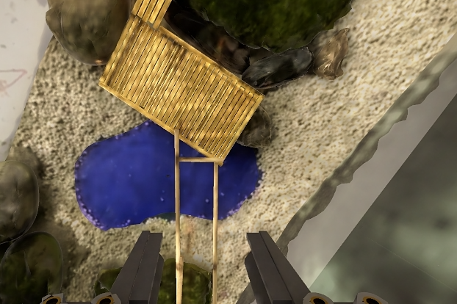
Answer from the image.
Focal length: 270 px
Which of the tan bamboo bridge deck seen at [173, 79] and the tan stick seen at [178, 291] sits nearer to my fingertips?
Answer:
The tan stick
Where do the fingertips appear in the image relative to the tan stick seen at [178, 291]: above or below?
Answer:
Above
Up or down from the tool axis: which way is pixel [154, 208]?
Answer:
Down
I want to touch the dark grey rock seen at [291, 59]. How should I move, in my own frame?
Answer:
6.0 cm to the right, 11.2 cm up and 5.5 cm forward
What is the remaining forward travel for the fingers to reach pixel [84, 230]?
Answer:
7.6 cm
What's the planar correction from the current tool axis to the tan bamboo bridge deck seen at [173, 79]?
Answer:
1.9 cm to the left and 9.8 cm up
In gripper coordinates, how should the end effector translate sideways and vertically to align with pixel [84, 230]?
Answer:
10.6 cm to the left and 3.0 cm down
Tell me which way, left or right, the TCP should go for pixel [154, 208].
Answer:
Left
